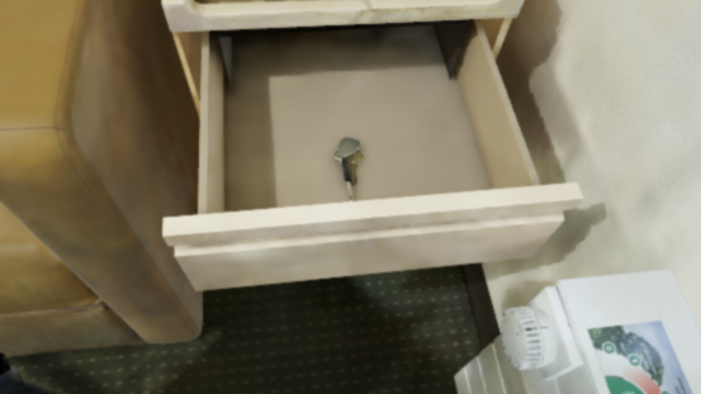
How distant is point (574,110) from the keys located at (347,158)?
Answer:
Around 30.5 centimetres
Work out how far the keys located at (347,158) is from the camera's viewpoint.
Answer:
Around 61.9 centimetres
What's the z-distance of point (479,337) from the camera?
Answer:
Around 106.2 centimetres
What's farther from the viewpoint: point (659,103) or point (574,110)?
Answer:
Point (574,110)
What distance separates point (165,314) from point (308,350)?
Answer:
Around 32.4 centimetres
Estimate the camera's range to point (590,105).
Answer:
Around 63.2 centimetres
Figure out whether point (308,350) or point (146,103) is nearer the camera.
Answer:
Point (146,103)
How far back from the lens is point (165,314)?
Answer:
Around 82.7 centimetres
